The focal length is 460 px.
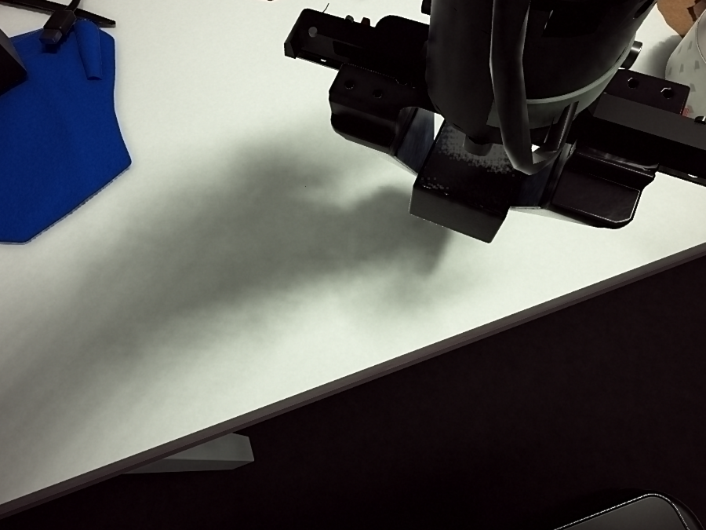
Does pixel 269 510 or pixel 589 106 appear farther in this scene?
pixel 269 510

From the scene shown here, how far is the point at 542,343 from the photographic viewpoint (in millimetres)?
1018

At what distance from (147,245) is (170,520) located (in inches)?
32.38

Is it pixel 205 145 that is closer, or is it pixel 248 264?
pixel 248 264

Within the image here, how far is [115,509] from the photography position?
0.907 meters

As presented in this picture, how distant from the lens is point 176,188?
0.313 meters

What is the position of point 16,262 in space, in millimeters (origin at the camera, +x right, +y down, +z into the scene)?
(-221, -2, 293)

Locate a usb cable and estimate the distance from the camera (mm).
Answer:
(56,27), 342 mm

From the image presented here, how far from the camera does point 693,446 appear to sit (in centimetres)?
93.2

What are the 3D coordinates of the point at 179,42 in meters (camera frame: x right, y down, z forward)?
(-0.144, -0.183, 0.369)

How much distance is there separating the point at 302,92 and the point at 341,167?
76mm

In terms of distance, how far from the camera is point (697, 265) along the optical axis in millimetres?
1082

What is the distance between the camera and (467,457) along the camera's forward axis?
3.057 ft

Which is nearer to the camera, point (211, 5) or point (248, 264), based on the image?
point (248, 264)

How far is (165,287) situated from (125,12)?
267 millimetres

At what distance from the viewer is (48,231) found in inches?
11.88

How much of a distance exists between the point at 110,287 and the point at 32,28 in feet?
0.883

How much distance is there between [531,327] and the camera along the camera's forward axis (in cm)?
103.3
